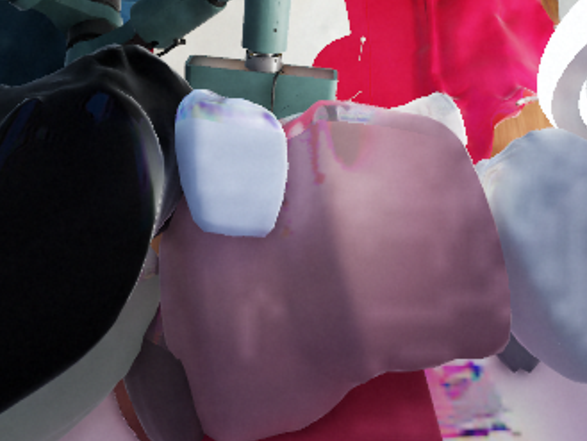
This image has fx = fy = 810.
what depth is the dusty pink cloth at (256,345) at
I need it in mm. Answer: 552mm
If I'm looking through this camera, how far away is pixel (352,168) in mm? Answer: 547mm
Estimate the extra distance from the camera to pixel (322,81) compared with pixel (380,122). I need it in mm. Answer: 242mm
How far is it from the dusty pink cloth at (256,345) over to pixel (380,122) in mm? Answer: 173mm
